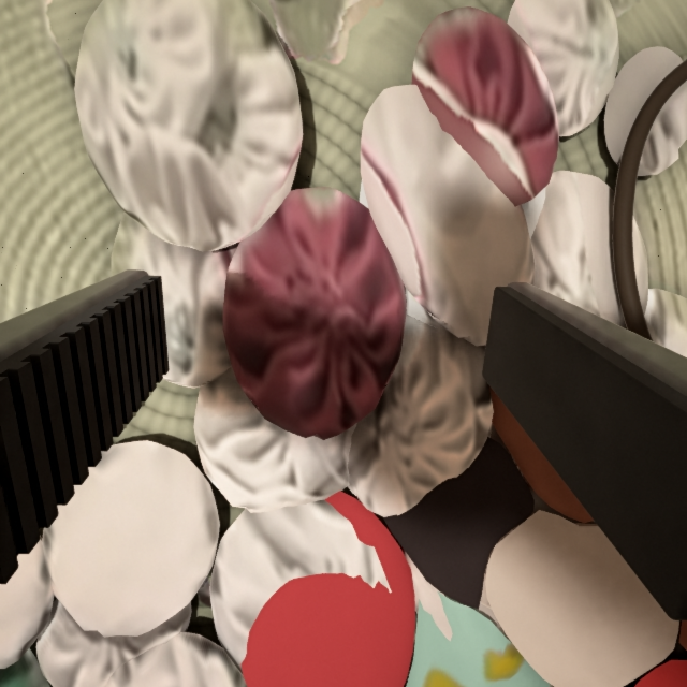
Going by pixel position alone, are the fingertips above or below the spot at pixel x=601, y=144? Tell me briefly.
The fingertips appear below the spot at pixel x=601, y=144 in the frame.
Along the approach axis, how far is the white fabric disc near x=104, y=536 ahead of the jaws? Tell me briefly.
1.4 cm from the fingertips.
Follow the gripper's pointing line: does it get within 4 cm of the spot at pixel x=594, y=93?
no
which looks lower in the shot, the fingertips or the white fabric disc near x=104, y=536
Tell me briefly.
In the shot, the white fabric disc near x=104, y=536 appears lower than the fingertips.
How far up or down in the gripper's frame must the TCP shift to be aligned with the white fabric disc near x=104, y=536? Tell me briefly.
Go 7.1 cm down.
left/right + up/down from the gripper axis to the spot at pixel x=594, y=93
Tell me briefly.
Go 8.4 cm right and 5.4 cm up.
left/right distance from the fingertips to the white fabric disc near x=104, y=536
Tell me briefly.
Just about 6.7 cm left.
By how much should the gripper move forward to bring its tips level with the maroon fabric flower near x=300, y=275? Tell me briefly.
About 3.2 cm.
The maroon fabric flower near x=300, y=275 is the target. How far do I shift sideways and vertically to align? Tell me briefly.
The move is 0.8 cm left and 0.3 cm up.
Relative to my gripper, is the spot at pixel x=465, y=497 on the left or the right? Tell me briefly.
Right, no doubt.
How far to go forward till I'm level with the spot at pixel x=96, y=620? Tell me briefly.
Approx. 0.6 cm.
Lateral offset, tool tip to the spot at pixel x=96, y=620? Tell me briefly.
7.0 cm left, approximately.
